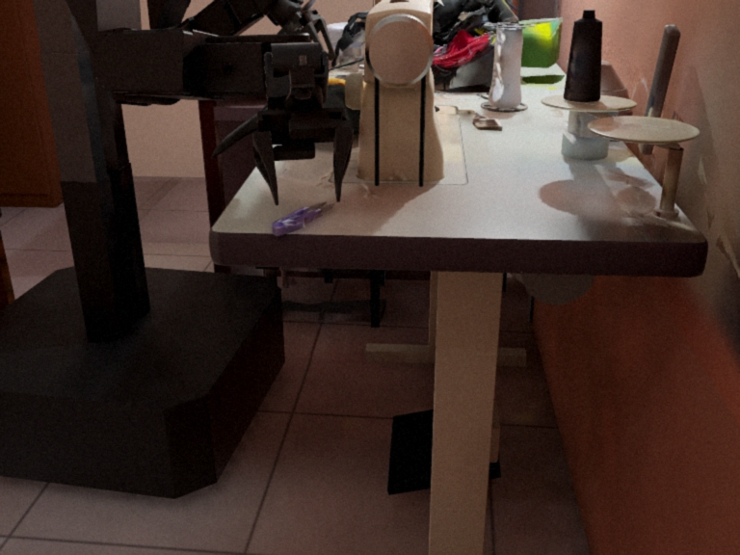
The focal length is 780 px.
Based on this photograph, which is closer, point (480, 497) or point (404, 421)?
point (480, 497)

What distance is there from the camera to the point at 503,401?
73.92 inches

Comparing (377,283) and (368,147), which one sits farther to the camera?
(377,283)

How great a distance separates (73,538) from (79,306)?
561mm

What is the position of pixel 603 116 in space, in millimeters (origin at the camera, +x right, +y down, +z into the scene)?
(296, -205, 985)

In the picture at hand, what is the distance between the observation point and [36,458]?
5.054 ft

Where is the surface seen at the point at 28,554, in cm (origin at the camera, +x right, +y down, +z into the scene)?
(-62.7, 50.9, 142.7)

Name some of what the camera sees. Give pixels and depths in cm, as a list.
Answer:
- sewing machine handwheel [387,57]: 89.7 cm
- purple thread snips [297,219]: 86.4 cm
- black thread cone [581,51]: 98.7 cm
- cream thread stand [631,125]: 89.5 cm

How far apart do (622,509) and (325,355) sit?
102.8cm

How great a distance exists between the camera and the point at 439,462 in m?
1.08

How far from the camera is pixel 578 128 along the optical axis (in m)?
1.07

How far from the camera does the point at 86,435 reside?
1.49 meters

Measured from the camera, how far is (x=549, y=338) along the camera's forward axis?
193.3cm

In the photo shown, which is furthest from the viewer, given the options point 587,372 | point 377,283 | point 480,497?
point 377,283

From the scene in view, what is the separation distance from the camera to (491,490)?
158.1 cm

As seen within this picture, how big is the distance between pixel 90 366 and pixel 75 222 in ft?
0.96

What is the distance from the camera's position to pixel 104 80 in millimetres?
1080

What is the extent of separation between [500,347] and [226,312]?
76.9 centimetres
